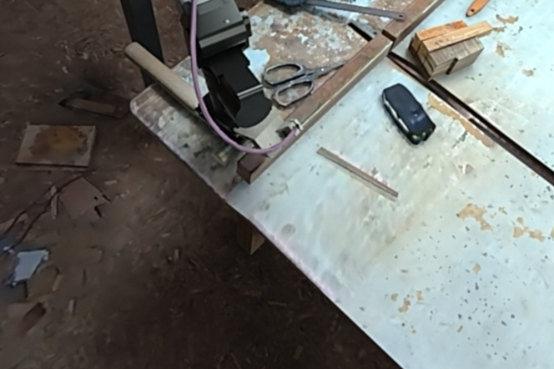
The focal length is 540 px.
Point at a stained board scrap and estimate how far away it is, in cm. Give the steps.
Position in the image: (78, 143)
Edge pixels: (21, 143), (92, 147)
Size in pixels = sqrt((92 - 21)**2 + (147 - 143)**2) = 71 px
Physical size ~ 21.7 cm
Depth = focal length * physical size / size in pixels = 540 * 21.7 / 71 = 165.0 cm
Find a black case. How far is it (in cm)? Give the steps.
Position in the image: (415, 116)
Edge pixels: (388, 86), (426, 140)
Size in pixels = sqrt((426 - 388)**2 + (140 - 86)**2) = 66 px
Physical size ~ 12.1 cm
Depth = focal length * physical size / size in pixels = 540 * 12.1 / 66 = 99.0 cm
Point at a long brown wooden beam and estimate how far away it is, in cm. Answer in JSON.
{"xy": [311, 109], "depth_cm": 94.0}
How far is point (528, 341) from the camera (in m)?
0.829
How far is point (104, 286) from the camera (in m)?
1.530
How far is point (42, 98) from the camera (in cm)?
180.9
